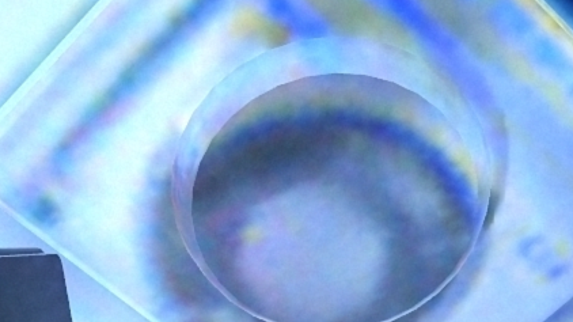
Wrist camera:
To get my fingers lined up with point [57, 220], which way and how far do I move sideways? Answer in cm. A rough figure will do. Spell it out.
left: three centimetres
